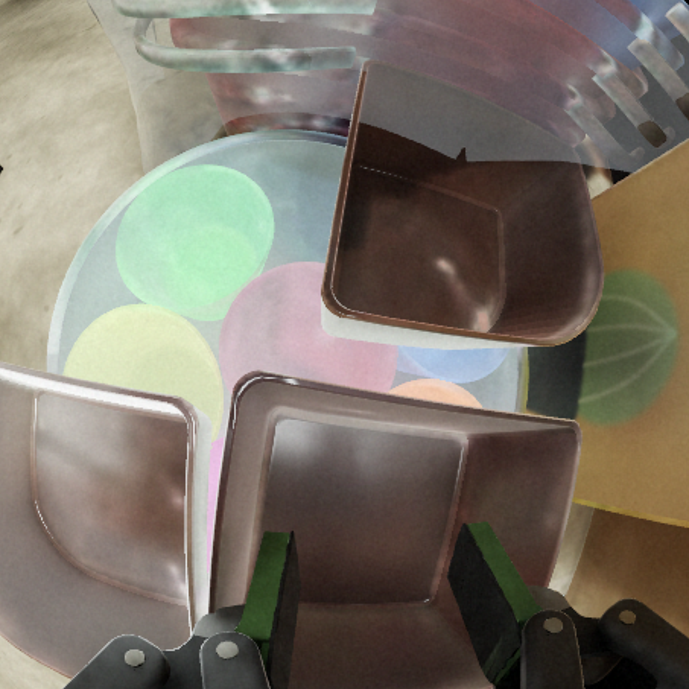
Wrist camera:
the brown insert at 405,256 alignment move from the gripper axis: 1.7cm to the right, 9.5cm up
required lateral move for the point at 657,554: right
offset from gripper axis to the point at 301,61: 2.4cm to the left, 15.8cm up
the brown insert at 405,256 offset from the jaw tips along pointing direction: 6.4cm
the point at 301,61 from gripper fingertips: 16.0cm
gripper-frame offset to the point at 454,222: 4.3cm to the right, 11.4cm up, 7.6cm forward
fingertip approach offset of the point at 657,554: 3.4cm
